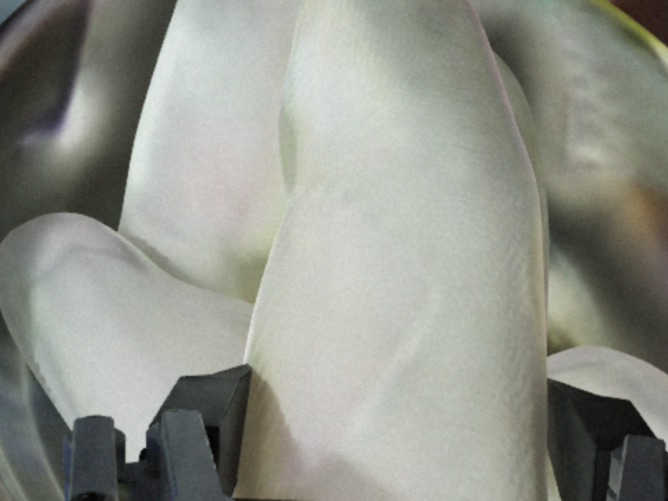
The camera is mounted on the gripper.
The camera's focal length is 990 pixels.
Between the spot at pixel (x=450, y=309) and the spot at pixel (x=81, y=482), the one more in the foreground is the spot at pixel (x=81, y=482).
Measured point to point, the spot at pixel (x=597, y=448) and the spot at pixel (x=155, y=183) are 20.9cm apart.
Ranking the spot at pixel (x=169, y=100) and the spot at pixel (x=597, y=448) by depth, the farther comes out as the spot at pixel (x=169, y=100).
